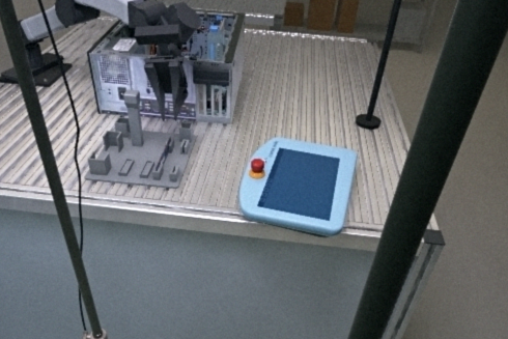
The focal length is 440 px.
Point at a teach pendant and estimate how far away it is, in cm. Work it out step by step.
Position in the image: (312, 178)
Edge pixels: (243, 174), (349, 196)
Size in the image = √((349 − 243)² + (196 − 174)²) = 108 px
Real size ≈ 22.4 cm
Distance from the camera = focal length × real size / size in the image = 440 × 22.4 / 108 = 91.3 cm
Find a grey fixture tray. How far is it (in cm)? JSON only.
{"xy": [135, 161], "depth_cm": 101.7}
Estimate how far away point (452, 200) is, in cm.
233.4
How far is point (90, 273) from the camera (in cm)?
106.3
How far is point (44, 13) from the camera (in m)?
0.63
